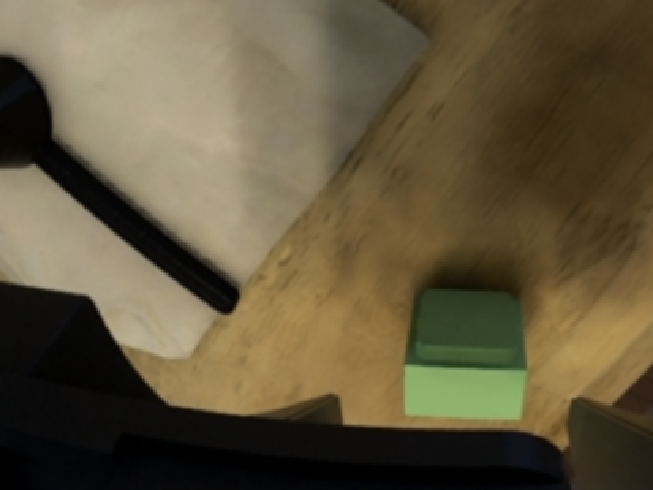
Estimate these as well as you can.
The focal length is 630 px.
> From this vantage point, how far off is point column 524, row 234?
0.171 m, roughly.
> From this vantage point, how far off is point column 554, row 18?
0.138 m, roughly.
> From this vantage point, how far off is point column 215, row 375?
0.227 m, roughly.
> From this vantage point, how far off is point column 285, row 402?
0.226 m, roughly.
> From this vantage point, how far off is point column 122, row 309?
0.217 m, roughly.
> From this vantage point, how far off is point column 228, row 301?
0.193 m, roughly.
